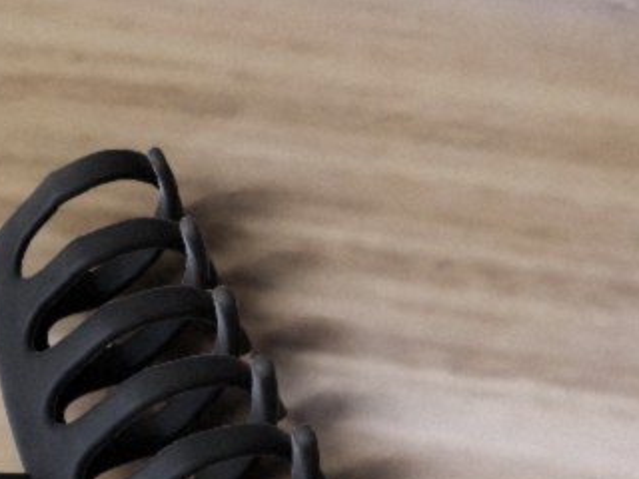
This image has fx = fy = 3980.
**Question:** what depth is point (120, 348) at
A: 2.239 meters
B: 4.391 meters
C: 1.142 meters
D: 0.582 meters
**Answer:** D

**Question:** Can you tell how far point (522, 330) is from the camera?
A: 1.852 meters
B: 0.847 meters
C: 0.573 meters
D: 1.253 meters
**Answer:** C

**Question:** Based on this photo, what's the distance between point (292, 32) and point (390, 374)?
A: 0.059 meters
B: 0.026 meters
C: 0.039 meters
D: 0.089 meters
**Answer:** A

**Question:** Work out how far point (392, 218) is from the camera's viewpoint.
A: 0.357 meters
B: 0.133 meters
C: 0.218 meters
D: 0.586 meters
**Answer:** D

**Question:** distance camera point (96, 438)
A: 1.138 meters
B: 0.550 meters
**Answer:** B

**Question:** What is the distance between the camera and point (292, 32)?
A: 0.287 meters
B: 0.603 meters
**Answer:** B

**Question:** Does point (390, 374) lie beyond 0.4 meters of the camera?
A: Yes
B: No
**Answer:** A

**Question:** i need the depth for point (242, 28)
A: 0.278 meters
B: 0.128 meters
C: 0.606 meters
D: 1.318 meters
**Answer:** C

